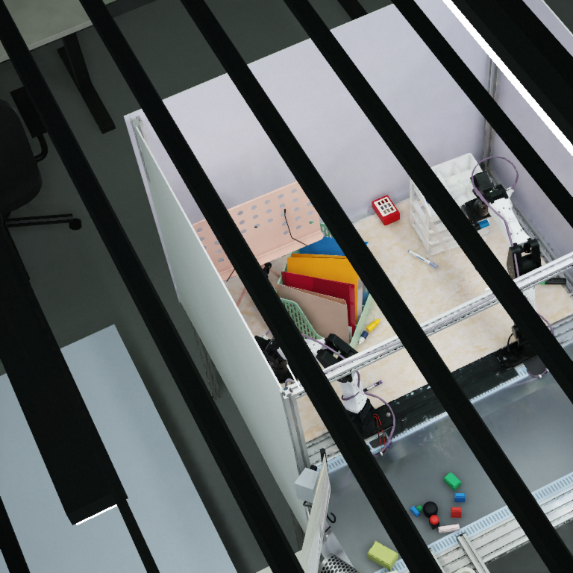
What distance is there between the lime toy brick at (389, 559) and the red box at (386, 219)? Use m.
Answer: 1.28 m
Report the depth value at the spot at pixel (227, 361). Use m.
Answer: 3.94 m
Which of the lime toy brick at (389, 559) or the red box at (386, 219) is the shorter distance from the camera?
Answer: the lime toy brick
